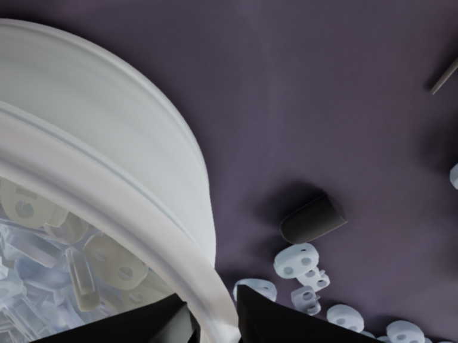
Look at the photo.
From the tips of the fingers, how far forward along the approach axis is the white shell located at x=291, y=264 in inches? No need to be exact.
3
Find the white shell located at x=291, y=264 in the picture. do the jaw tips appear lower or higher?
lower
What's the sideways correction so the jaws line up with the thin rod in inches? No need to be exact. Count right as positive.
3
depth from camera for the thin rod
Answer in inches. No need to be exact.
6
